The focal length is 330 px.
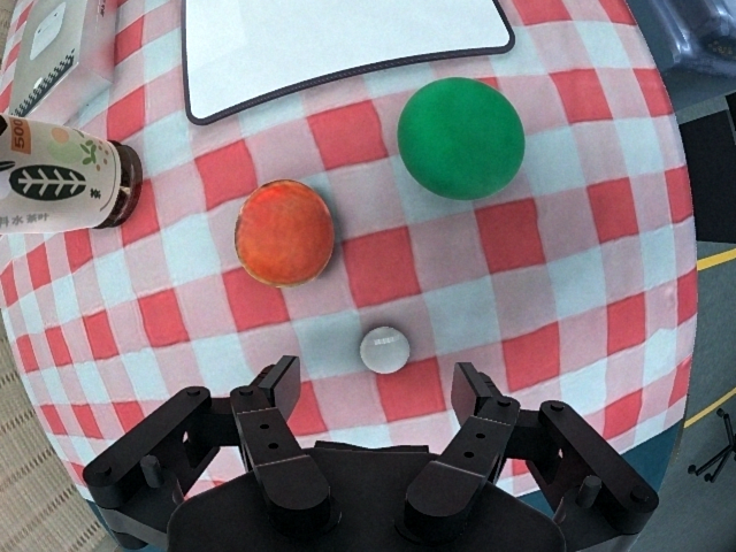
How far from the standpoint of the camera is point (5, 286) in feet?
0.675

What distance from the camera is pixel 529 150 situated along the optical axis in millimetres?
174

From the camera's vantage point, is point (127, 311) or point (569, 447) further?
point (127, 311)

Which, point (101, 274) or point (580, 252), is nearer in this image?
point (580, 252)

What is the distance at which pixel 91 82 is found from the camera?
16.2 centimetres

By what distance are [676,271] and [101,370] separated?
18.86 inches

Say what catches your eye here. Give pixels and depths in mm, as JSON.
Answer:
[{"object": "small white round disc", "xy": [388, 351], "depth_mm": 185}, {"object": "green ball", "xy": [484, 144], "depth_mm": 121}]

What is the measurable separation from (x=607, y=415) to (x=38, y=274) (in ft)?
1.717

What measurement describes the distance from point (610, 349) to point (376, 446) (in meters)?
0.178

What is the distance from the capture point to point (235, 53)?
17.2cm

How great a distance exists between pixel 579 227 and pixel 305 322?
18.2 cm

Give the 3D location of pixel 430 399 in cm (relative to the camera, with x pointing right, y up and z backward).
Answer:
(4.0, -7.9, -19.6)

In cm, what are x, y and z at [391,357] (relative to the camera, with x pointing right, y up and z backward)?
(1.4, -4.7, -18.6)

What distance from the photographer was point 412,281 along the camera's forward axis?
187mm

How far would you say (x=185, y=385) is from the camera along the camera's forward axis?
0.206m

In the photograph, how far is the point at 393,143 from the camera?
7.02 inches

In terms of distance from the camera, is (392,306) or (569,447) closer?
(569,447)

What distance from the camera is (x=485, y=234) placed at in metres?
0.182
